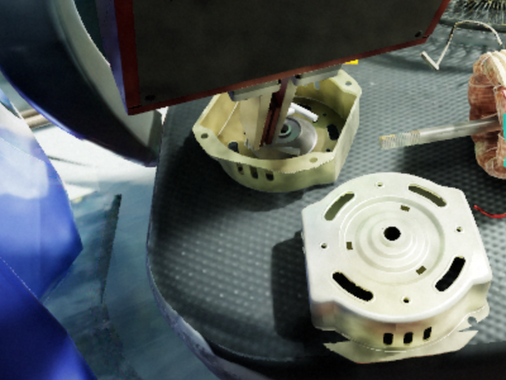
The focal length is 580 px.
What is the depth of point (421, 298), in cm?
26.7
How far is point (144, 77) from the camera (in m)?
0.235
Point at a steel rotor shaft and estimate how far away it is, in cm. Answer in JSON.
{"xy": [463, 131], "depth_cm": 32.6}
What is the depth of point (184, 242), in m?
0.329
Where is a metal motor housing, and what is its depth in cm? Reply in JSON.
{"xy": [405, 250], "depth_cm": 28.4}
